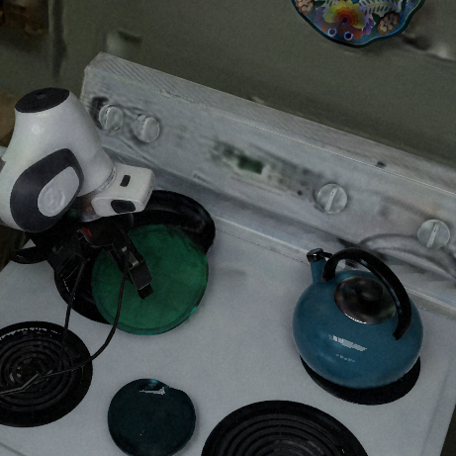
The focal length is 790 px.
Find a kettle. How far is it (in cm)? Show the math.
Location: (356, 295)
Edges: (364, 276), (364, 324)
Size in the image = 324 - 276 = 48 px
Actual size ≈ 7.2 cm
Depth = focal length × actual size / size in the image = 790 × 7.2 / 48 = 118.5 cm
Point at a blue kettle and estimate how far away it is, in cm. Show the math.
Location: (387, 352)
Edges: (343, 386), (375, 256)
Size in the image = √((375 - 343)² + (386 - 256)²) = 134 px
Actual size ≈ 20.2 cm
Depth = focal length × actual size / size in the image = 790 × 20.2 / 134 = 119.1 cm
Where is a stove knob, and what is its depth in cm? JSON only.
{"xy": [115, 115], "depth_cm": 134.5}
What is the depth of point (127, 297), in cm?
127.3
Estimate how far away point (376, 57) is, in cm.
124.3
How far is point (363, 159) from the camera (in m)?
1.208
